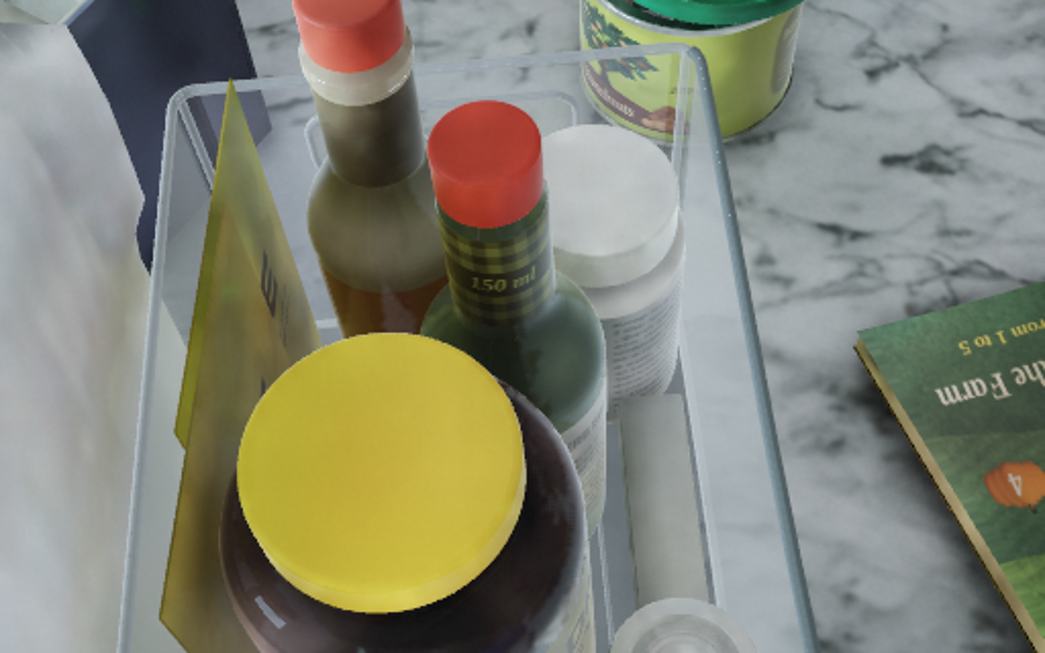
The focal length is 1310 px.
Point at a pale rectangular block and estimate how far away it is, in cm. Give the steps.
Pixel: (668, 464)
Endpoints: (624, 504), (695, 496)
Span in the image = √((695 - 624)² + (504 - 496)²) = 71 px
Actual span ≈ 2.2 cm
Distance from the camera = focal length · actual span / span in the image = 1310 · 2.2 / 71 = 40.6 cm
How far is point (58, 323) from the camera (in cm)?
26.5
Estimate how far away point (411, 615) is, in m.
0.259
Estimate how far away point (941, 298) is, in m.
0.462
